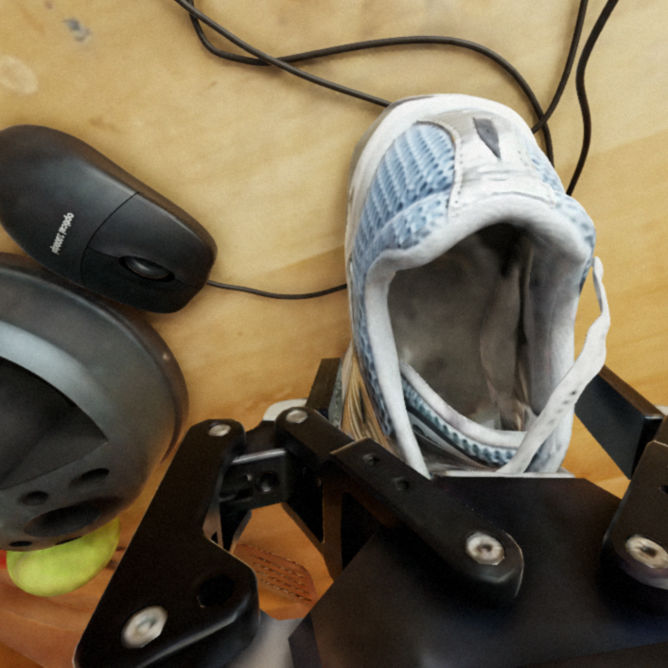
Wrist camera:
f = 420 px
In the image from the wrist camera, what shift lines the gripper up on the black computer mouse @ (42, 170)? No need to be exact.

left by 17cm, then up by 8cm

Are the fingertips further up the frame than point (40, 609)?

yes

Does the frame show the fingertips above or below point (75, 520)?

above

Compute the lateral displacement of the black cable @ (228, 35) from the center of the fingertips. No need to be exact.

left by 9cm

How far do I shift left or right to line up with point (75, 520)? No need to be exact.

left by 19cm

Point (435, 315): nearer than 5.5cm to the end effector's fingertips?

yes

